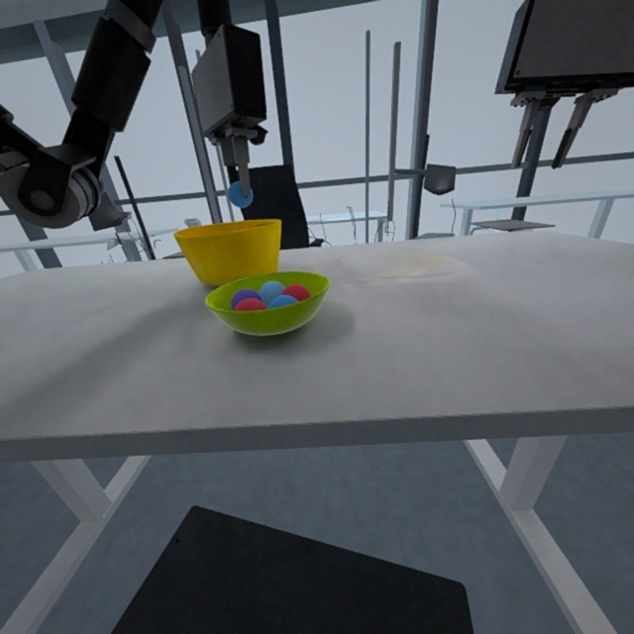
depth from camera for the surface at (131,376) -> 24.9 cm
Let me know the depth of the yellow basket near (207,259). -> 44.9 cm
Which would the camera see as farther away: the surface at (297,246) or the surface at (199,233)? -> The surface at (297,246)
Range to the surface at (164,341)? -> 31.1 cm
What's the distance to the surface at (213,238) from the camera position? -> 42.5 cm
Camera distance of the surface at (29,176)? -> 24.6 cm
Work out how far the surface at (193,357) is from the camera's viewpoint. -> 27.3 cm
